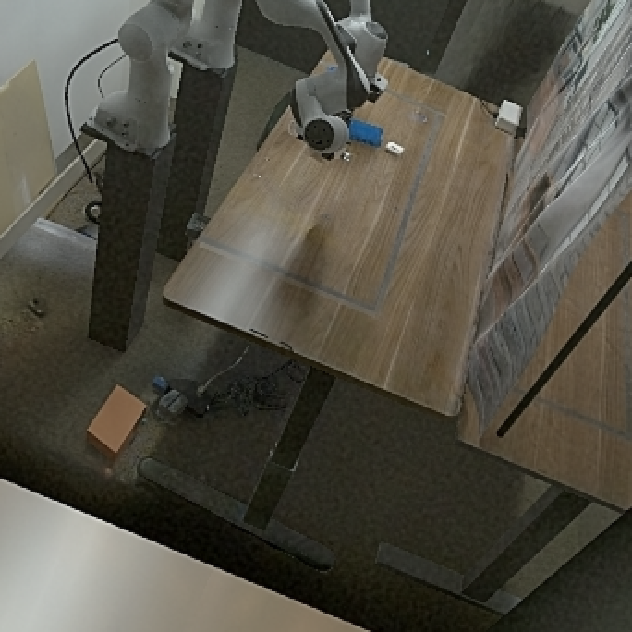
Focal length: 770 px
What's the distance to the spot at (503, 152) from the camera position?
(1) 2.59 meters
(2) 0.61 meters
(3) 1.25 meters
(4) 5.33 meters
Answer: (1) 2.59 meters
Estimate how far from the lens the orange box located at (119, 424) is.
(1) 4.09 meters
(2) 2.46 meters
(3) 1.48 meters
(4) 6.80 meters
Answer: (2) 2.46 meters
i need the depth for the spot at (63, 431)
(1) 2.47 meters
(2) 1.27 meters
Answer: (1) 2.47 meters
Please report the distance between the lens and the spot at (100, 363).
(1) 2.66 meters
(2) 5.49 meters
Answer: (1) 2.66 meters
Can you tell if the spot at (474, 496) is more than 1 meter away from the camera?
(1) No
(2) Yes
Answer: (2) Yes
Compared with the spot at (226, 376), is the spot at (595, 601) closer to the camera?
(1) No
(2) Yes
Answer: (2) Yes
